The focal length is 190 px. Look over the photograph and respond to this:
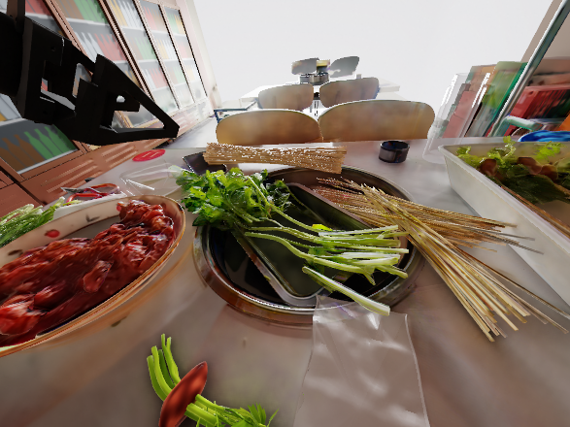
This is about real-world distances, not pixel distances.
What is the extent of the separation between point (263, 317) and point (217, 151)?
0.430m

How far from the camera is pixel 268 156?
482 millimetres

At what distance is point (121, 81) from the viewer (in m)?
0.164

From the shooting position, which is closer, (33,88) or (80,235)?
(33,88)

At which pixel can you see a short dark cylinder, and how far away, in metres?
[393, 153], 0.437 metres

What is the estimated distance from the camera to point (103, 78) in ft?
0.507

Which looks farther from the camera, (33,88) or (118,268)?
(118,268)

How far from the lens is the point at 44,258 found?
0.257 meters

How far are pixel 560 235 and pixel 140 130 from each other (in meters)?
0.412

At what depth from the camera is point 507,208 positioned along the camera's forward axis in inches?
8.73

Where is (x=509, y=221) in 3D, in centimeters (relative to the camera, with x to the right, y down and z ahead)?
(28.2, 1.0, 22.3)

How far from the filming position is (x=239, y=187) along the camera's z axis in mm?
350

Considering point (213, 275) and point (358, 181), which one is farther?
point (358, 181)

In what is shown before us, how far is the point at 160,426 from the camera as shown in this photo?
5.57 inches

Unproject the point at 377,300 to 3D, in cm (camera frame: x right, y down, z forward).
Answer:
(10.5, 9.8, 20.7)

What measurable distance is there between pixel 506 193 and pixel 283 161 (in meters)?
0.382

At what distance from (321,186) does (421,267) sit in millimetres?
314

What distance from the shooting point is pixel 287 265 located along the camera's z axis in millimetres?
326
